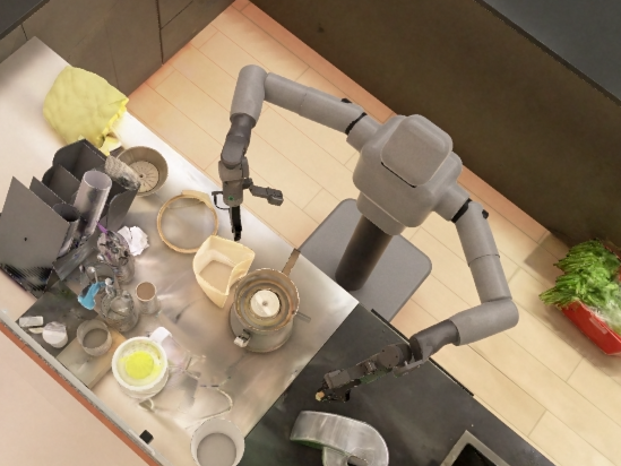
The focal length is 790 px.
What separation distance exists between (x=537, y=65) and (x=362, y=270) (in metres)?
1.006

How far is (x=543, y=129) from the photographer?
319.0cm

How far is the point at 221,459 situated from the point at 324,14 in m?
2.139

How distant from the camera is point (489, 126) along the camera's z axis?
11.168 feet

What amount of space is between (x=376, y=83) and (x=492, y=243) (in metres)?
1.747

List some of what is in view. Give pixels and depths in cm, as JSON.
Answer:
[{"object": "red basket", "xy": [596, 335], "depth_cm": 342.7}, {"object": "yellow cloth", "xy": [88, 108], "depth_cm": 260.8}, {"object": "dark grey organiser box", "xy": [103, 188], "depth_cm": 234.3}]

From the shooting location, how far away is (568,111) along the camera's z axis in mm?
3023

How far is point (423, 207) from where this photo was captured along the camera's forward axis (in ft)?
7.198

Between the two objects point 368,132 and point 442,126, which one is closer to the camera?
point 368,132

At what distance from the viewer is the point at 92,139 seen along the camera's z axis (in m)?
2.583

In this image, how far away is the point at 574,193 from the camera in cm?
335.8

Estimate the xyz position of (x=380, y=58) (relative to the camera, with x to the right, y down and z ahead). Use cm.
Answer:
(31.6, -78.7, 356.6)

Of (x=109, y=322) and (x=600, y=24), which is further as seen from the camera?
(x=600, y=24)

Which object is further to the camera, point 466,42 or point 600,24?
point 466,42

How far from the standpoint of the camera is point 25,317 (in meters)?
2.335

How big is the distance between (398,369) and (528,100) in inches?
62.47

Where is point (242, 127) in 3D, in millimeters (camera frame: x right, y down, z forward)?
(-186, -290, 2157)

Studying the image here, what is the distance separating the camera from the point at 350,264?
292.3 cm
